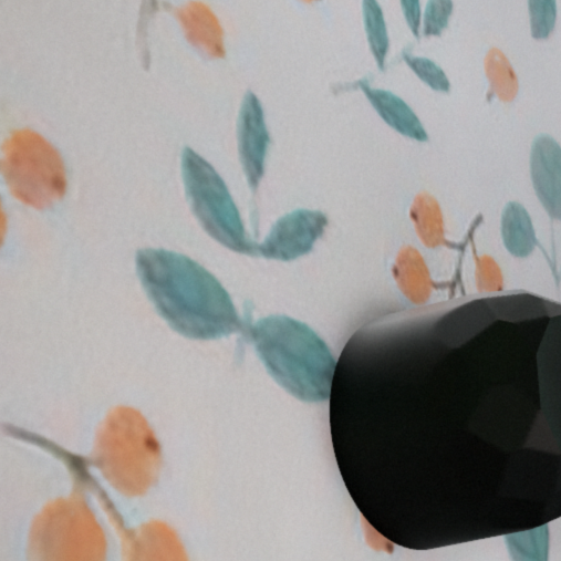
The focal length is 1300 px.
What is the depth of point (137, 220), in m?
0.35
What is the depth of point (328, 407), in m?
0.39
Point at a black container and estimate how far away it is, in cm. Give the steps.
Location: (473, 466)
Edges: (456, 297), (503, 534)
Size in the image = sqrt((503 - 456)^2 + (534 - 297)^2) = 242 px
Real size ≈ 7.1 cm
Depth = focal length * real size / size in the image = 1300 * 7.1 / 242 = 38.1 cm
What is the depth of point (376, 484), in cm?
38.3
